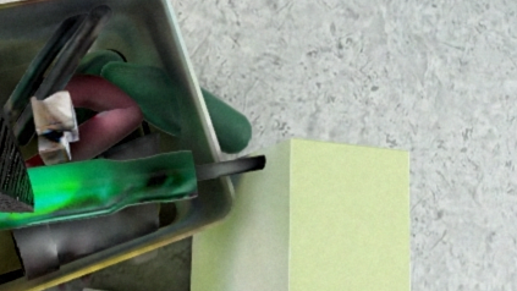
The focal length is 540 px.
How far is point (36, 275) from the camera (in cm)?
25.2
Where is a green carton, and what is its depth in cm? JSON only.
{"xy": [274, 286], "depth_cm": 23.0}
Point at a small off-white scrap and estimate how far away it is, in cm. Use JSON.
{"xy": [49, 130], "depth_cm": 25.3}
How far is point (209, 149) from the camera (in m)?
0.26
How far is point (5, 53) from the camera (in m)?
0.28
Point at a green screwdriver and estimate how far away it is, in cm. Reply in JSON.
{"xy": [142, 177], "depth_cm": 23.7}
